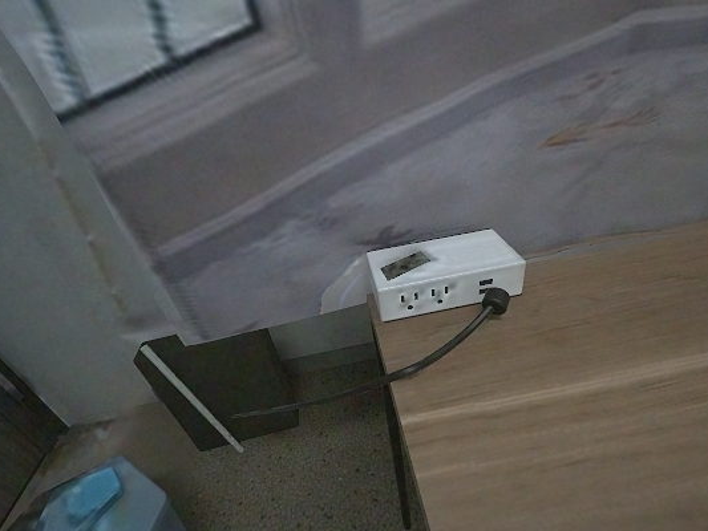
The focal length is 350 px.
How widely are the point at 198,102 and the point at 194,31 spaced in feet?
0.152

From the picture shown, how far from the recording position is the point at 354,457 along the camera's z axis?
3.597 ft

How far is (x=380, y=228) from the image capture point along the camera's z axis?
0.365 meters

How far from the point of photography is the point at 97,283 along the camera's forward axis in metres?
1.110

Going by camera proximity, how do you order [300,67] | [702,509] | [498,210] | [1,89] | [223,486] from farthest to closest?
1. [223,486]
2. [1,89]
3. [498,210]
4. [300,67]
5. [702,509]

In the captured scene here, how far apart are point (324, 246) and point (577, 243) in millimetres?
310

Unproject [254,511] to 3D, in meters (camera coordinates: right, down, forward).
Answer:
(-0.281, 0.703, 1.013)

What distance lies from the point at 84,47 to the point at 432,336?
1.117 feet

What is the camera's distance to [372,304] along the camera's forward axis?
362 millimetres

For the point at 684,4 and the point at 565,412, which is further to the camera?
the point at 684,4

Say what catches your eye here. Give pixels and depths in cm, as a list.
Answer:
- white power outlet box [450, 279]: 31.7 cm

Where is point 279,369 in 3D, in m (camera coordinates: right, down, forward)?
(-0.226, 0.321, 1.090)

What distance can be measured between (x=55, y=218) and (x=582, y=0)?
1233 mm

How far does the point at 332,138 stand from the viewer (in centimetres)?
31.5

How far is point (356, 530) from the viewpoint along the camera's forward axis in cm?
93.2

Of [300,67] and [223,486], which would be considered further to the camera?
[223,486]

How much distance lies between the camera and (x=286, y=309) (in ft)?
1.263

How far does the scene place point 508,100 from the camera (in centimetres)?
32.2
